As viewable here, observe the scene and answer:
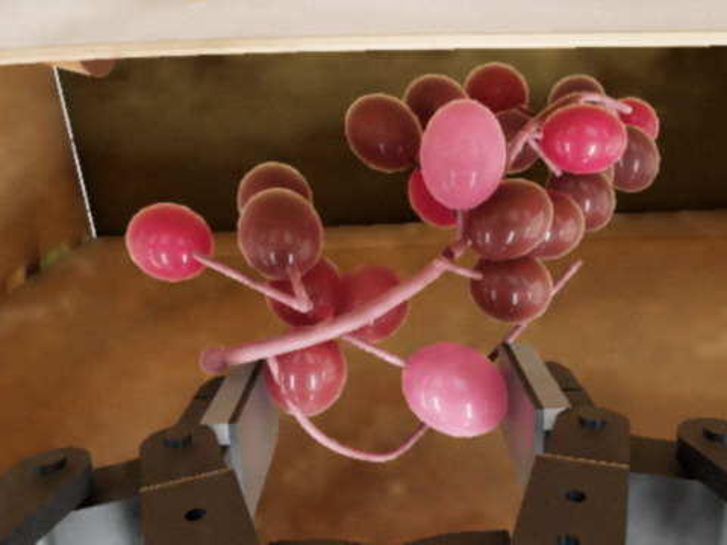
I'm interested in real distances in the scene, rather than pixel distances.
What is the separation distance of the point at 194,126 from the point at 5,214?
10.4 cm

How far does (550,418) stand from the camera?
116mm

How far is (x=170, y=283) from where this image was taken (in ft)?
0.919

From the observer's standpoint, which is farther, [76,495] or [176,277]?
[176,277]

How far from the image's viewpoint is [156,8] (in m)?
0.080

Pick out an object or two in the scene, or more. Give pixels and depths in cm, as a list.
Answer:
- dark red grapes (497,220): 14.5 cm

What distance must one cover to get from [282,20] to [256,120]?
0.926ft

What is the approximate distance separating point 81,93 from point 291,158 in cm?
10.6

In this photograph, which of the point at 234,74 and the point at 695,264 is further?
the point at 234,74

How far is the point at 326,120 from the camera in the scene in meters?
0.337

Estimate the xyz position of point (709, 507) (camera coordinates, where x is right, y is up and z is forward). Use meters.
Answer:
(0.053, -0.036, 0.098)

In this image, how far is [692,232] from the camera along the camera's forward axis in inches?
11.89

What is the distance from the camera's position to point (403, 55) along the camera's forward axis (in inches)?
12.73

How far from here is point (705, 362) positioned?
21.2 centimetres

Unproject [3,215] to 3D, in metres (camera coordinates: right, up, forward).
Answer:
(-0.140, 0.022, 0.267)

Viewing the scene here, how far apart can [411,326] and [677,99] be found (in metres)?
0.197

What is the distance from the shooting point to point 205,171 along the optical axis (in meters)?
0.349

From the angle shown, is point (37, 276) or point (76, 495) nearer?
point (76, 495)
